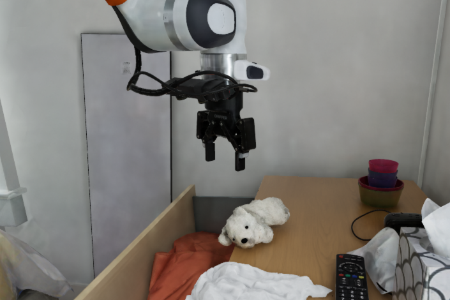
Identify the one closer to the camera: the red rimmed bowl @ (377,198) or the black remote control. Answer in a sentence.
Of the black remote control and the red rimmed bowl @ (377,198), the one nearer the lens is the black remote control.
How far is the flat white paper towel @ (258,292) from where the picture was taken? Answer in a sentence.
The range from the camera to the flat white paper towel @ (258,292) is 59.2 centimetres.
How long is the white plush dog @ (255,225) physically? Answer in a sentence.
Measured end to end, the white plush dog @ (255,225) is approximately 16.4 centimetres.
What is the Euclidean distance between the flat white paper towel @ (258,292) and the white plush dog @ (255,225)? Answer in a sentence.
The distance separating the flat white paper towel @ (258,292) and the white plush dog @ (255,225) is roughly 18.7 centimetres.
